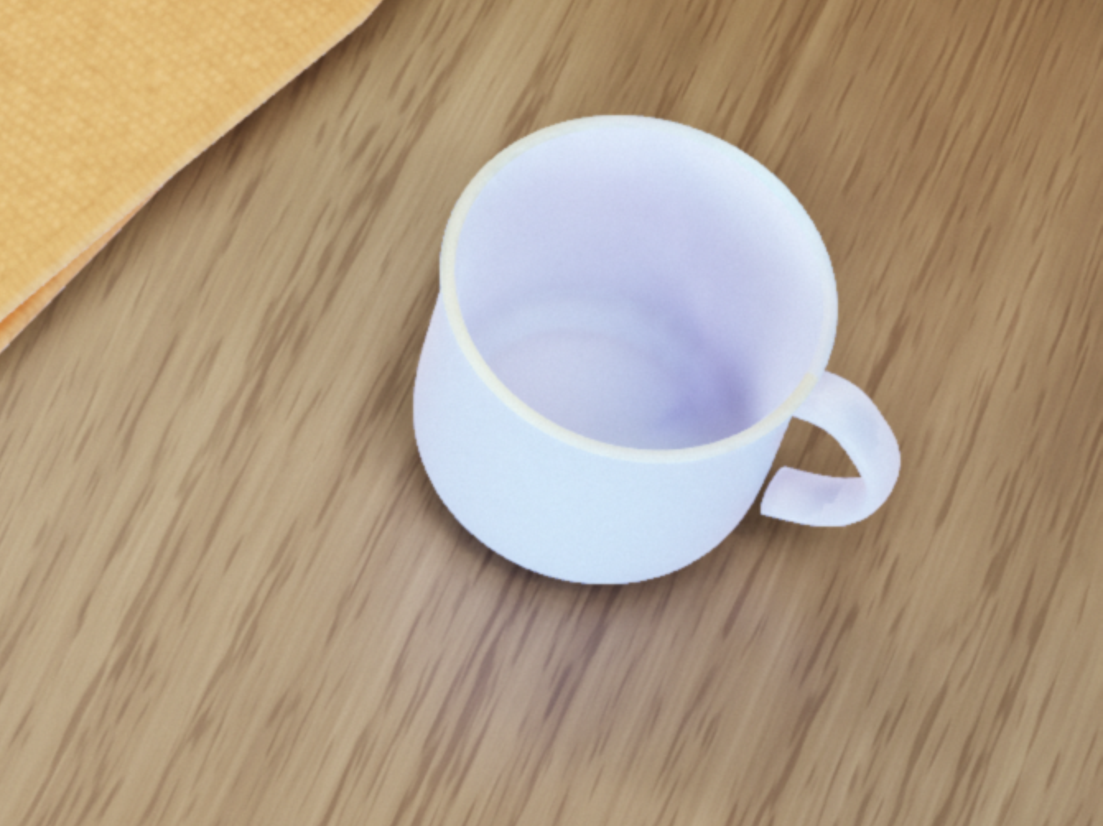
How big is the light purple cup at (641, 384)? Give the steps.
Real size ≈ 6.2 cm
Endpoints: (568, 120), (690, 562)
Apparent size = √((690 - 568)² + (562 - 120)²) = 459 px
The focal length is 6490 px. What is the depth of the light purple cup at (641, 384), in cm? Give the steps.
Distance = focal length × real size / apparent size = 6490 × 6.2 / 459 = 87.7 cm
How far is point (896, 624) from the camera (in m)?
0.882
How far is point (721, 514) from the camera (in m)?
0.865
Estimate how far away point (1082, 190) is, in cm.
92.2
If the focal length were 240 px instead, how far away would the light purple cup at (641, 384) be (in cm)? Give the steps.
Distance = focal length × real size / apparent size = 240 × 6.2 / 459 = 3.2 cm
